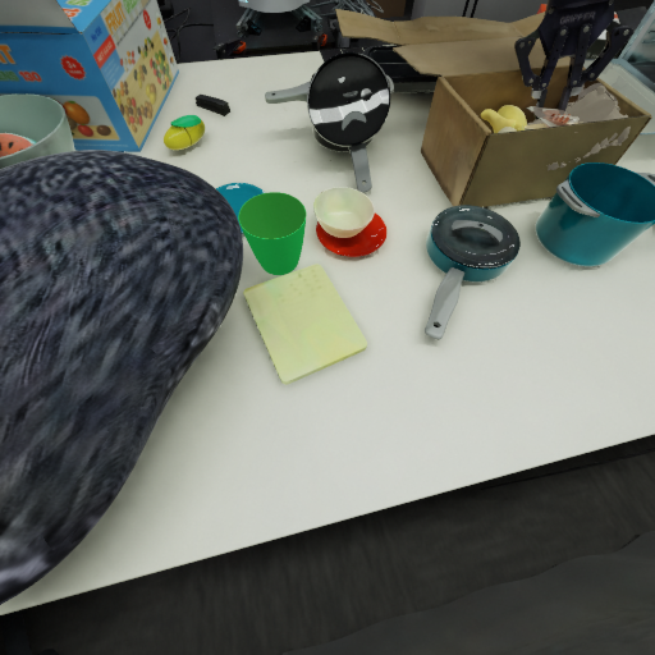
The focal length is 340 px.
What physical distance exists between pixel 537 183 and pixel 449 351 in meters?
0.305

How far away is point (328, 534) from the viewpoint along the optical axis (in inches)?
37.52

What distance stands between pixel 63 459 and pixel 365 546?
93.9 cm

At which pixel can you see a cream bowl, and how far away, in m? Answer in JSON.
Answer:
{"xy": [352, 210], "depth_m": 0.482}

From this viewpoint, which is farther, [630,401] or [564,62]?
[564,62]

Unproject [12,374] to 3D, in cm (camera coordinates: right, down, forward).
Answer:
(-19.9, 2.9, 21.2)

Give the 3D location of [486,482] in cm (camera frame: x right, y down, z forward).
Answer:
(48.7, 47.5, 102.6)

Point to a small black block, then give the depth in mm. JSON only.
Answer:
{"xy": [215, 106], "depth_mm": 621}

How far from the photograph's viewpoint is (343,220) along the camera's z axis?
0.482m

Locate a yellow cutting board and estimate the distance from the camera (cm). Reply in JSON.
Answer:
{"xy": [301, 346], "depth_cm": 37.9}

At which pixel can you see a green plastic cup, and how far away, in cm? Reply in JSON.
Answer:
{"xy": [276, 252], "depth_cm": 38.7}

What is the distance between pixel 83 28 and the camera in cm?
43.2

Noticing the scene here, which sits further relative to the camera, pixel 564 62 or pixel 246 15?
pixel 246 15

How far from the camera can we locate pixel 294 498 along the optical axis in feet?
1.019

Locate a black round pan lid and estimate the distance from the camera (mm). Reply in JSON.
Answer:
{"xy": [360, 108], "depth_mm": 496}

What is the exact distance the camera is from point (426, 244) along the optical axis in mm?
459

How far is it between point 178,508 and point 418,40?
0.784m

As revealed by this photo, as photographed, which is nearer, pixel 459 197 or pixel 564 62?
pixel 459 197

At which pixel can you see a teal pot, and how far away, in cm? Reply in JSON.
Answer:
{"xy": [592, 233], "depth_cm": 40.7}

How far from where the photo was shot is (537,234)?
1.553 ft

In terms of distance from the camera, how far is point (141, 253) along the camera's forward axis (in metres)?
0.254

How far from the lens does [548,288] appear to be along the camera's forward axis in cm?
43.7

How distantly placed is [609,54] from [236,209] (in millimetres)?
541
